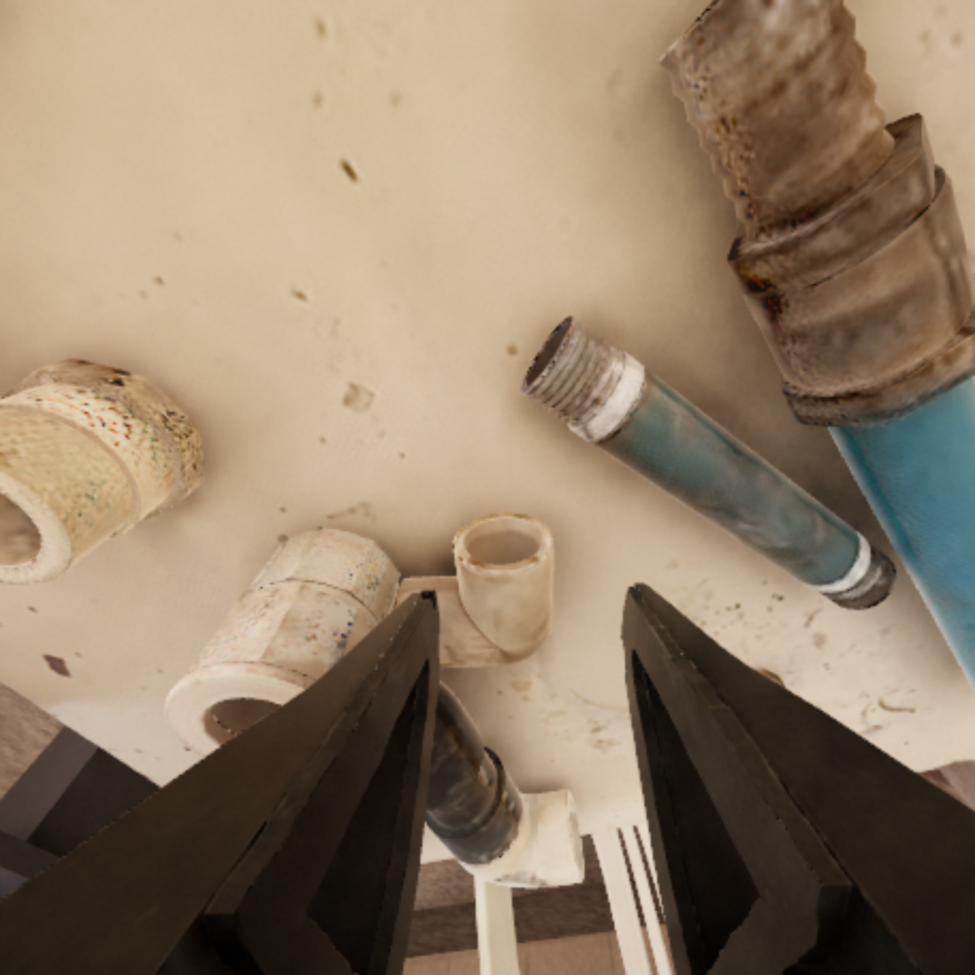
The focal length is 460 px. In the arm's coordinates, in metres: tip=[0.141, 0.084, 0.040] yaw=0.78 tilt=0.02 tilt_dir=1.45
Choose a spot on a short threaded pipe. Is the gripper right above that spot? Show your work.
Short threaded pipe: pixel (589, 372)
Going straight down, the gripper lands at: (526, 506)
Gap right in the image ≈ 0.014 m
Gap up in the image ≈ 0.045 m
Image right, in the arm's axes = (cos(yaw), sin(yaw)) = (cos(0.78), sin(0.78)) = (0.711, 0.703)
Image up, in the arm's axes = (-sin(yaw), cos(yaw)) = (-0.703, 0.711)
Move = gap right × image right + gap up × image up = 0.014 × (0.711, 0.703) + 0.045 × (-0.703, 0.711) = (-0.022, 0.042) m
New position = tip + move = (0.141, 0.084) + (-0.022, 0.042) = (0.119, 0.126) m
Distance to move = √((-0.022)² + 0.042²) = 0.047 m
Lined up (within 0.02 m)? 0.047 ≥ 0.02, so no
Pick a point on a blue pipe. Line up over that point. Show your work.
Blue pipe: pixel (882, 265)
Going straight down, the gripper lands at: (526, 506)
Gap right in the image ≈ 0.058 m
Gap up in the image ≈ 0.065 m
Image right, in the arm's axes = (cos(yaw), sin(yaw)) = (cos(0.78), sin(0.78)) = (0.711, 0.703)
Image up, in the arm's axes = (-sin(yaw), cos(yaw)) = (-0.703, 0.711)
Move = gap right × image right + gap up × image up = 0.058 × (0.711, 0.703) + 0.065 × (-0.703, 0.711) = (-0.004, 0.087) m
New position = tip + move = (0.141, 0.084) + (-0.004, 0.087) = (0.137, 0.171) m
Distance to move = √((-0.004)² + 0.087²) = 0.087 m
Lined up before the move (within 0.02 m)? 0.087 ≥ 0.02, so no
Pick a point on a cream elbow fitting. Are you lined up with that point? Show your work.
Cream elbow fitting: pixel (515, 594)
Going straight down, the gripper lands at: (526, 506)
Gap right in the image ≈ -0.003 m
Gap up in the image ≈ -0.009 m
Image right, in the arm's axes = (cos(yaw), sin(yaw)) = (cos(0.78), sin(0.78)) = (0.711, 0.703)
Image up, in the arm's axes = (-sin(yaw), cos(yaw)) = (-0.703, 0.711)
Move = gap right × image right + gap up × image up = -0.003 × (0.711, 0.703) + (-0.009) × (-0.703, 0.711) = (0.004, -0.009) m
New position = tip + move = (0.141, 0.084) + (0.004, -0.009) = (0.145, 0.075) m
Distance to move = √(0.004² + (-0.009)²) = 0.010 m
Lined up (within 0.02 m)? 0.010 < 0.02, so yes
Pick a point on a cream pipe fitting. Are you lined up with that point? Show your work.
Cream pipe fitting: pixel (54, 468)
Going straight down, the gripper lands at: (526, 506)
Gap right in the image ≈ -0.091 m
Gap up in the image ≈ 0.034 m
Image right, in the arm's axes = (cos(yaw), sin(yaw)) = (cos(0.78), sin(0.78)) = (0.711, 0.703)
Image up, in the arm's axes = (-sin(yaw), cos(yaw)) = (-0.703, 0.711)
Move = gap right × image right + gap up × image up = -0.091 × (0.711, 0.703) + 0.034 × (-0.703, 0.711) = (-0.089, -0.040) m
New position = tip + move = (0.141, 0.084) + (-0.089, -0.040) = (0.052, 0.044) m
Distance to move = √((-0.089)² + (-0.040)²) = 0.098 m
Lined up (within 0.02 m)? 0.098 ≥ 0.02, so no
